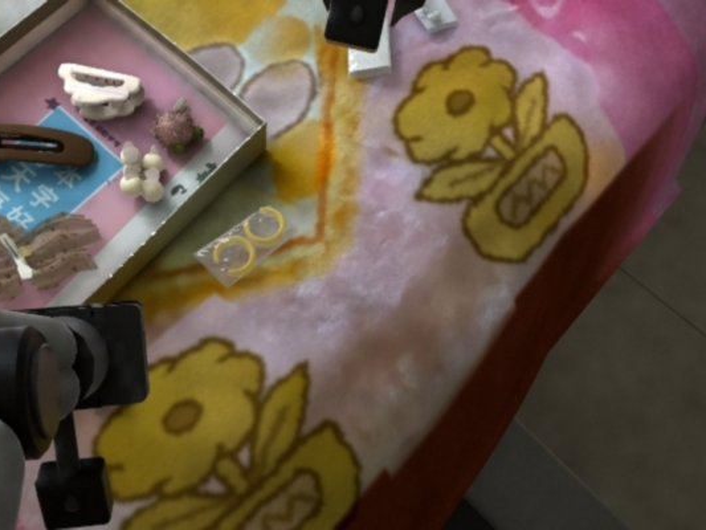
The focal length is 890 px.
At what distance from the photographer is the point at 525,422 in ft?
4.537

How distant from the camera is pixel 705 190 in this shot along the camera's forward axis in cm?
155.9

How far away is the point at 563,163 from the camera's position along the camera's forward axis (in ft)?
2.890

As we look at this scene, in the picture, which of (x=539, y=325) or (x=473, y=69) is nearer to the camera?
(x=473, y=69)

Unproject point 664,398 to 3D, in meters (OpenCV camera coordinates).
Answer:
(0.498, 0.213, 1.419)

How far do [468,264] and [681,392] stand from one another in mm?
763

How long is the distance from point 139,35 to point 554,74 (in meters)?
0.410

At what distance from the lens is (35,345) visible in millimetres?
427

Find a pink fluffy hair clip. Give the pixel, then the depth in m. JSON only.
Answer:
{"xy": [168, 133], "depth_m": 0.797}

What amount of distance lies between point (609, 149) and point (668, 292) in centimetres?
65.4

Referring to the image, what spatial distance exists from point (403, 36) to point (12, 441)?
0.619 meters

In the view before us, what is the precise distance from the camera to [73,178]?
0.799 meters

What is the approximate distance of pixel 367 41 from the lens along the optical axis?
2.187 ft

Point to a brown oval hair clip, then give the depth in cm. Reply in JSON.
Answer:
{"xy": [80, 146], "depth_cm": 79.8}

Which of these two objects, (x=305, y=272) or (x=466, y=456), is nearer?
(x=305, y=272)

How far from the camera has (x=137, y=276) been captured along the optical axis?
778mm

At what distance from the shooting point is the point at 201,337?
2.486 feet

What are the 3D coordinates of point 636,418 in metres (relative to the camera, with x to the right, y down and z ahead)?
(0.449, 0.242, 1.403)

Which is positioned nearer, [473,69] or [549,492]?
[473,69]
